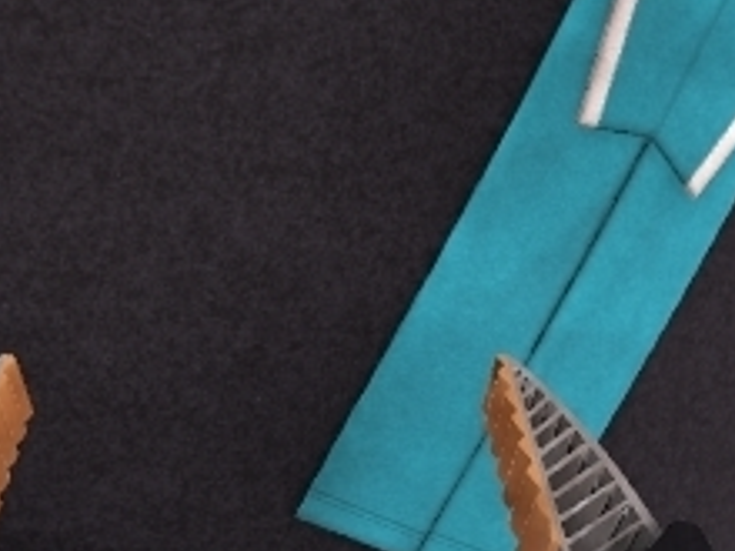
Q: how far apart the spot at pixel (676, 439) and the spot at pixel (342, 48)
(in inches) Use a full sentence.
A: In the real scene, the spot at pixel (676, 439) and the spot at pixel (342, 48) are separated by 13.7 in, point to point.
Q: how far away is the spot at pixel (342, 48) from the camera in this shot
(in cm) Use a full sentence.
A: In this image, the depth of the spot at pixel (342, 48) is roughly 36.3 cm.
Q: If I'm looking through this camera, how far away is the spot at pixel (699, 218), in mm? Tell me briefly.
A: The spot at pixel (699, 218) sits 475 mm from the camera.
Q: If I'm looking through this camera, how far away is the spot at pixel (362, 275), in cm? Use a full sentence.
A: The camera is separated from the spot at pixel (362, 275) by 39.7 cm.
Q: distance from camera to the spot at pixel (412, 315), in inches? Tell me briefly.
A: The spot at pixel (412, 315) sits 16.1 in from the camera.
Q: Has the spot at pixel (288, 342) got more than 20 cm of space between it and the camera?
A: Yep
